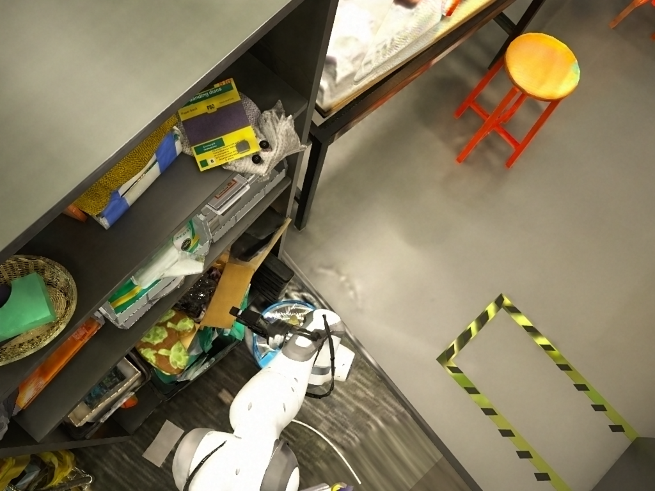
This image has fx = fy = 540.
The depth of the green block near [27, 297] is 83.3 cm.
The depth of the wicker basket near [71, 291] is 88.3 cm.
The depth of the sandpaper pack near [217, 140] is 102.3 cm.
